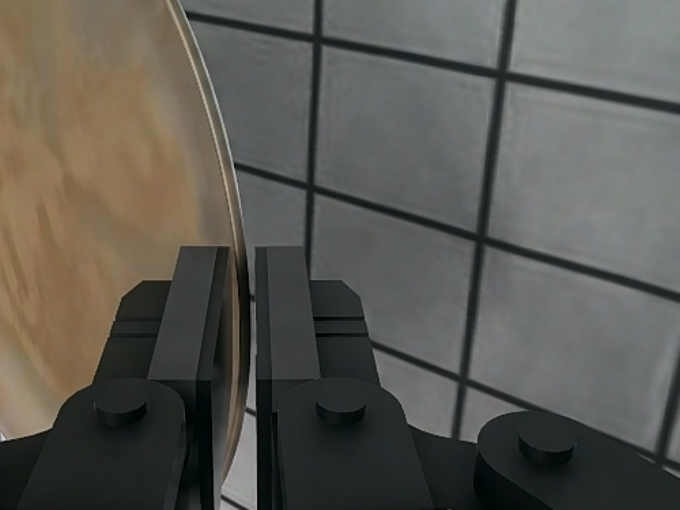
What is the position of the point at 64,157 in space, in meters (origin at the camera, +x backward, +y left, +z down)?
(-0.178, 0.052, -0.019)

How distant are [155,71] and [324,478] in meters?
0.086

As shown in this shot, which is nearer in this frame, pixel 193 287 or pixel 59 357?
pixel 193 287

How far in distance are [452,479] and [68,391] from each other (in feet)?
0.427

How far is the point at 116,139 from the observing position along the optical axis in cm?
16.2

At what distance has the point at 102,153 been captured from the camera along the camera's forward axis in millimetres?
167

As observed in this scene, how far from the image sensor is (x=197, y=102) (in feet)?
0.462

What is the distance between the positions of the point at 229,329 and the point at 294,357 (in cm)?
2.8

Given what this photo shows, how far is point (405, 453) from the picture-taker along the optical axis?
8.6cm

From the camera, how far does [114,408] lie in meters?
0.088

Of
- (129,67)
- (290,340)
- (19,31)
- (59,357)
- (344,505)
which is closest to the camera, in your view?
(344,505)

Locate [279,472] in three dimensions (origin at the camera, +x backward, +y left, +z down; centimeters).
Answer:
(-9.2, 0.6, 2.1)

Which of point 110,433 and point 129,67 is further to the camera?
point 129,67

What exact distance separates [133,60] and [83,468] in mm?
87

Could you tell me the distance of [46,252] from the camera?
0.193m

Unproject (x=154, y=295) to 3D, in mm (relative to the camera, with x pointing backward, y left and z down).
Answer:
(-123, 24, 5)

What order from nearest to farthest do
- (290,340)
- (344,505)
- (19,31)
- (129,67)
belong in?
(344,505) → (290,340) → (129,67) → (19,31)

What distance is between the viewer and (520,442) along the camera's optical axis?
8.7 cm

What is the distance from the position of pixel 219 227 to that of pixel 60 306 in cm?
6.5

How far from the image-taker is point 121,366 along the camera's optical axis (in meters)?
0.107

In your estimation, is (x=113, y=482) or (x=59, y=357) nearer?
(x=113, y=482)

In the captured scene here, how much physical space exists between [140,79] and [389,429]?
8.5 centimetres

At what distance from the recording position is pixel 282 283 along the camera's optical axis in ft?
0.389
